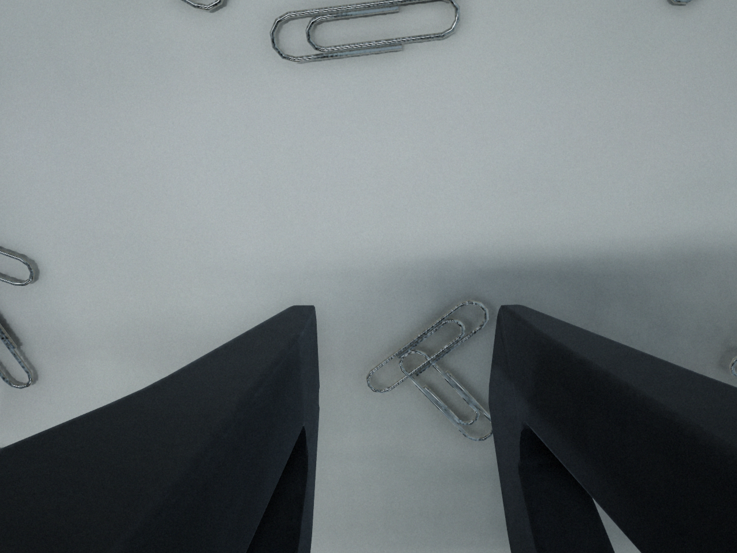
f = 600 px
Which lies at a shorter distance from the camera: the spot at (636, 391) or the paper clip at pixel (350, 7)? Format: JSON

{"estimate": "spot at (636, 391)"}

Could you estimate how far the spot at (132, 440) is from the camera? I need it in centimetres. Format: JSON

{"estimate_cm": 2.8}

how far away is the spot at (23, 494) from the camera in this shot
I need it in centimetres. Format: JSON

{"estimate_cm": 2.3}

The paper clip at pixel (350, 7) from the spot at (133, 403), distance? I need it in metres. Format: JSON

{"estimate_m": 0.072}

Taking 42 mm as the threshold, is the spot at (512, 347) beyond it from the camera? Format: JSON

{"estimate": true}

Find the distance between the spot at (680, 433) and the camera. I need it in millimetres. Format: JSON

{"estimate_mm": 31}

